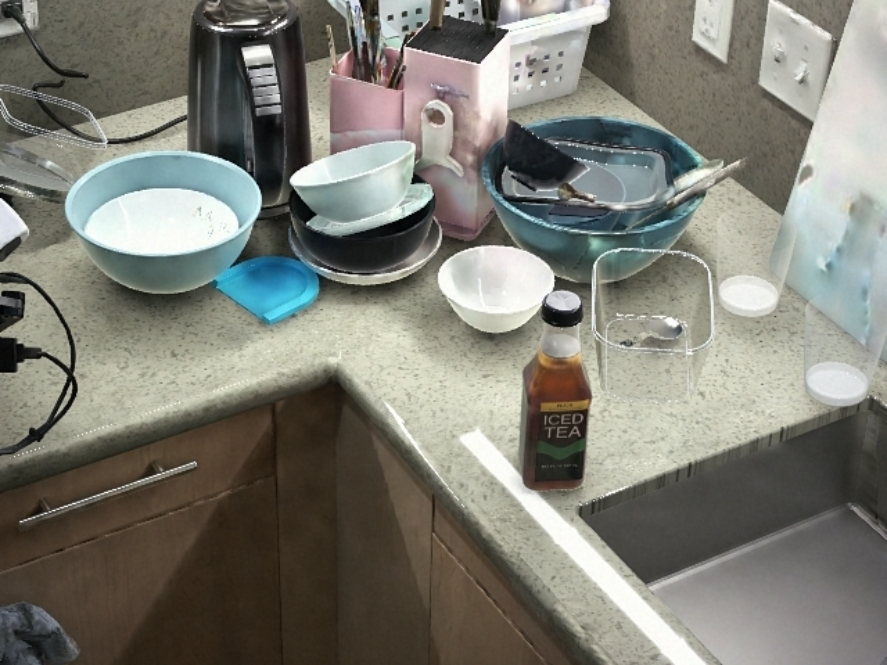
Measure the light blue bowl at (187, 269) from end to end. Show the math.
Physical span ≈ 20.5 cm
Opposite edges: (68, 222), (253, 222)
Apparent span = 253 − 68 = 185 px
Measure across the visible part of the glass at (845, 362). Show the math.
Physical span ≈ 12.5 cm
Opposite edges: (845, 291), (845, 407)
Apparent span = 407 − 291 = 116 px
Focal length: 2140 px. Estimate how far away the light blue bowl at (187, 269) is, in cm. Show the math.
Distance from the camera = focal length × physical span ÷ apparent span = 2140 × 20.5 ÷ 185 = 237.1 cm
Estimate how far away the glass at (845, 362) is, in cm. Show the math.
Distance from the camera = focal length × physical span ÷ apparent span = 2140 × 12.5 ÷ 116 = 230.6 cm
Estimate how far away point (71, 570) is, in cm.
234.6
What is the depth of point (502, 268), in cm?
242.4
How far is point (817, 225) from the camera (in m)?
2.423
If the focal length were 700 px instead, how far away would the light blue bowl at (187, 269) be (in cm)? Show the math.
Distance from the camera = focal length × physical span ÷ apparent span = 700 × 20.5 ÷ 185 = 77.6 cm
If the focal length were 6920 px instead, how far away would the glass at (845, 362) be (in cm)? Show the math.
Distance from the camera = focal length × physical span ÷ apparent span = 6920 × 12.5 ÷ 116 = 745.7 cm
